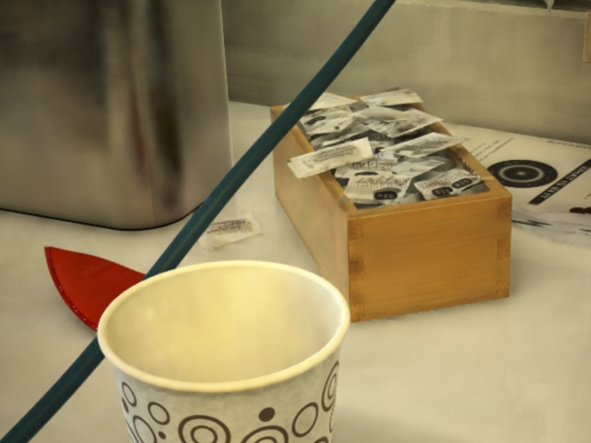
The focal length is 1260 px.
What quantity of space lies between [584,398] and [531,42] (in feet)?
1.095

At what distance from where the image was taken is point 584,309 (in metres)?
0.666

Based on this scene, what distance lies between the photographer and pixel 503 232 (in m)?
0.663

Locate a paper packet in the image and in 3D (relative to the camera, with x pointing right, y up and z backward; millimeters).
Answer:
(390, 130), at (54, 52, -719)

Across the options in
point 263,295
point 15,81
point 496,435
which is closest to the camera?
point 263,295

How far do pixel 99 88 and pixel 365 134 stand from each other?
159mm

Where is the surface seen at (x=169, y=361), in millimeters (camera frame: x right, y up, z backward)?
(-48, -53, -480)

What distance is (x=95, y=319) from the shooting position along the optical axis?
2.182ft

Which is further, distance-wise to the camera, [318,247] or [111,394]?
[318,247]

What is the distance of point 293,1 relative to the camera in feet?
3.052

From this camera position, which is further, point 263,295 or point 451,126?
point 451,126

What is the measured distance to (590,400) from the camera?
58.8cm

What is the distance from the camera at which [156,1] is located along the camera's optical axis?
730 mm

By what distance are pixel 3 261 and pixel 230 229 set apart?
13.7 centimetres

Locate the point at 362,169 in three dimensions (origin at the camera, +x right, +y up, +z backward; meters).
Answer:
(0.036, 0.028, -0.681)

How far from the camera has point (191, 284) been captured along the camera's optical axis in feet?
1.567

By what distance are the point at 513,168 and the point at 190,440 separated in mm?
462

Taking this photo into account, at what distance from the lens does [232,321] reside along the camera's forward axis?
0.485 metres
